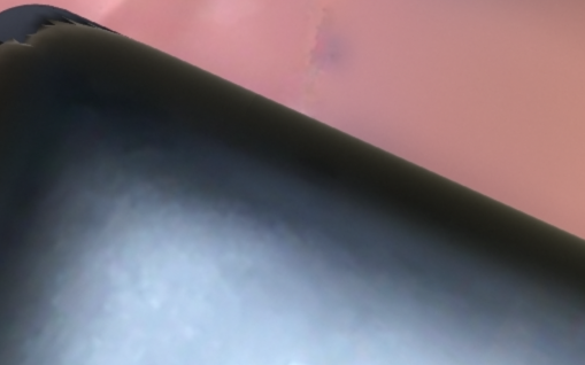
The distance from the camera to the point at (77, 281) is 51 centimeters.
From the viewpoint of this photo, the point at (144, 99) is 53 centimeters away.
The point at (131, 147) is at a depth of 52 centimeters.
Between the point at (130, 356) and the point at (107, 85), the distance is 6 centimeters.
Measured point to point, the point at (213, 253) and the point at (144, 99) are 4 centimeters apart.
Measured in 3D, the distance from the point at (194, 339) to the point at (131, 147) is 4 centimeters.
Looking through the camera, the point at (194, 339) is about 51 centimeters away.
From where the picture was taken, the point at (107, 85) is about 53 centimeters away.
